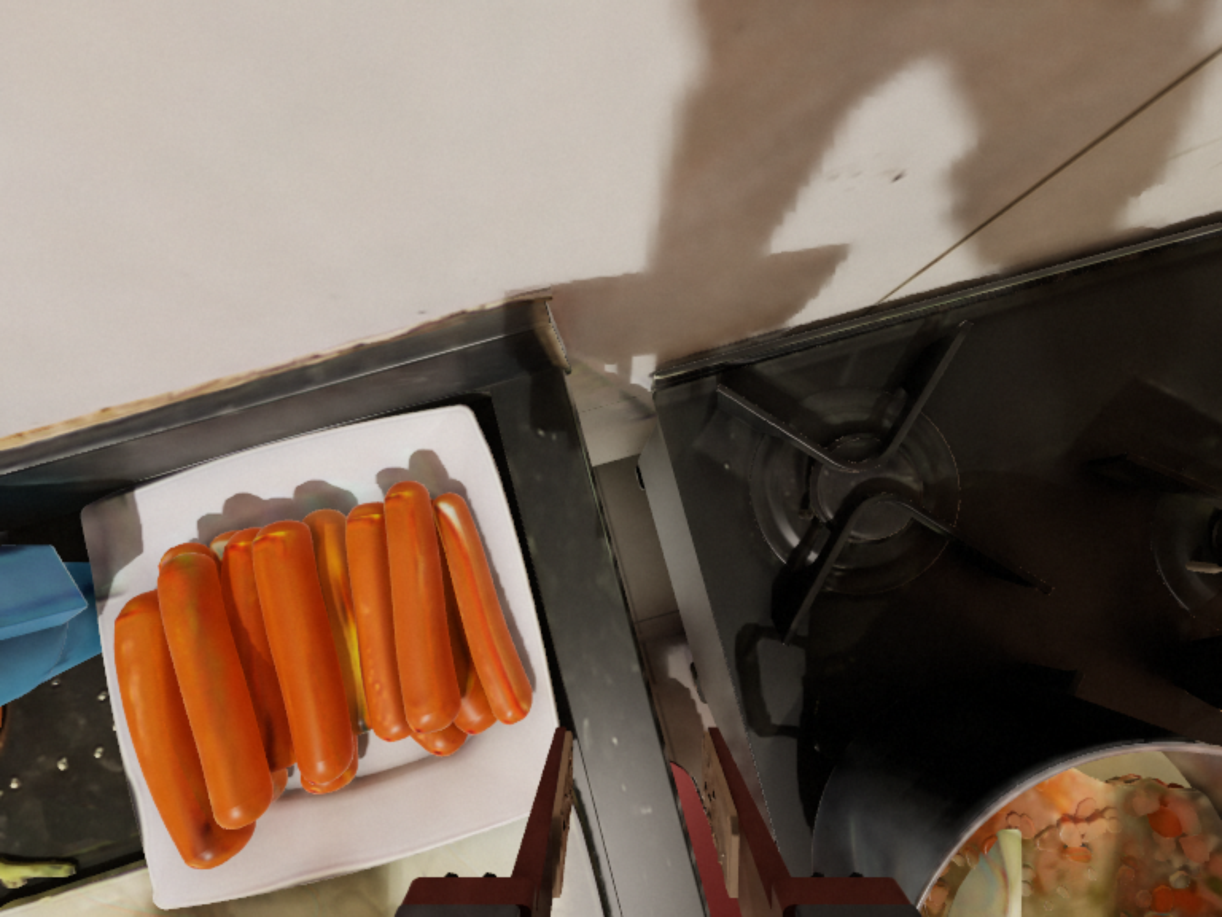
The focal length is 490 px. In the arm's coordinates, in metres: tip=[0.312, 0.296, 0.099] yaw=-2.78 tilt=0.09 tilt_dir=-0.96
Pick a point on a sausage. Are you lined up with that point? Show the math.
Sausage: pixel (411, 591)
Spot straight below the gripper: (632, 665)
Error right in the image ≈ -0.105 m
Error up in the image ≈ 0.046 m
Image right, in the arm's axes = (cos(yaw), sin(yaw)) = (cos(-2.78), sin(-2.78)) = (-0.935, -0.354)
Image up, in the arm's axes = (-sin(yaw), cos(yaw)) = (0.354, -0.935)
Move = error right * image right + error up * image up = -0.105 * (-0.935, -0.354) + 0.046 * (0.354, -0.935) = (0.114, -0.006) m
Goal = tip + move = (0.312, 0.296) + (0.114, -0.006) = (0.426, 0.290) m
Distance to move = sqrt(0.114^2 + (-0.006)^2) = 0.114 m
Lined up (within 0.02 m)? 0.114 >= 0.02, so no
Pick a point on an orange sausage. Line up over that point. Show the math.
Orange sausage: pixel (229, 750)
Spot straight below the gripper: (632, 665)
Error right in the image ≈ -0.179 m
Error up in the image ≈ -0.022 m
Image right, in the arm's axes = (cos(yaw), sin(yaw)) = (cos(-2.78), sin(-2.78)) = (-0.935, -0.354)
Image up, in the arm's axes = (-sin(yaw), cos(yaw)) = (0.354, -0.935)
Move = error right * image right + error up * image up = -0.179 * (-0.935, -0.354) + (-0.022) * (0.354, -0.935) = (0.160, 0.084) m
Goal = tip + move = (0.312, 0.296) + (0.160, 0.084) = (0.472, 0.380) m
Distance to move = sqrt(0.160^2 + 0.084^2) = 0.181 m
Lined up to begin with (within 0.02 m)? 0.181 >= 0.02, so no
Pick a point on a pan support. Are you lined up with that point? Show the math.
Pan support: pixel (802, 591)
Spot straight below the gripper: (632, 665)
Error right in the image ≈ 0.120 m
Error up in the image ≈ 0.023 m
Image right, in the arm's axes = (cos(yaw), sin(yaw)) = (cos(-2.78), sin(-2.78)) = (-0.935, -0.354)
Image up, in the arm's axes = (-sin(yaw), cos(yaw)) = (0.354, -0.935)
Move = error right * image right + error up * image up = 0.120 * (-0.935, -0.354) + 0.023 * (0.354, -0.935) = (-0.104, -0.064) m
Goal = tip + move = (0.312, 0.296) + (-0.104, -0.064) = (0.208, 0.232) m
Distance to move = sqrt((-0.104)^2 + (-0.064)^2) = 0.122 m
Lined up (within 0.02 m)? 0.122 >= 0.02, so no
